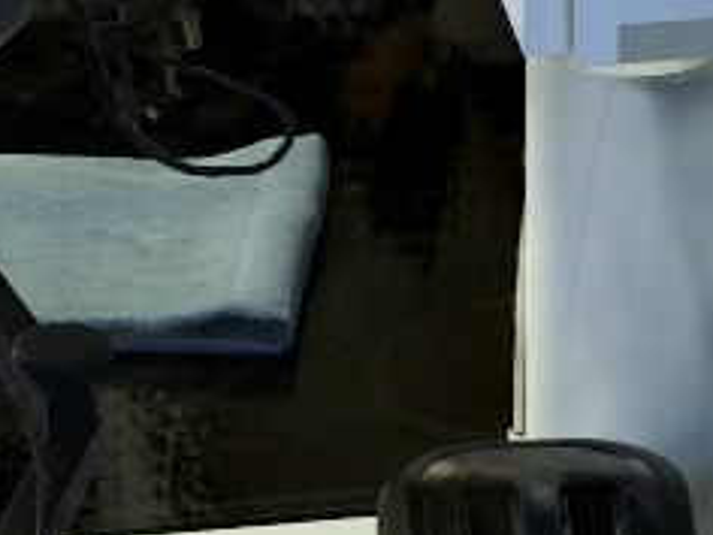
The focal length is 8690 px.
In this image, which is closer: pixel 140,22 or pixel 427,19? Pixel 140,22.
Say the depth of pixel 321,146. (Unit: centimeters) 466 centimetres.
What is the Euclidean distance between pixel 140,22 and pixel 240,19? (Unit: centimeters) 80 centimetres.
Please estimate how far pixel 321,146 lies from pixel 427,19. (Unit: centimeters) 20 centimetres.
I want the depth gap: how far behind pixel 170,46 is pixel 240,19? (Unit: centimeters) 72 centimetres.
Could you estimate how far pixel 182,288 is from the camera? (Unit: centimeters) 451 centimetres.
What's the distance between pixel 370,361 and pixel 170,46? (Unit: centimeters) 40 centimetres.
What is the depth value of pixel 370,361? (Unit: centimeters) 448 centimetres.
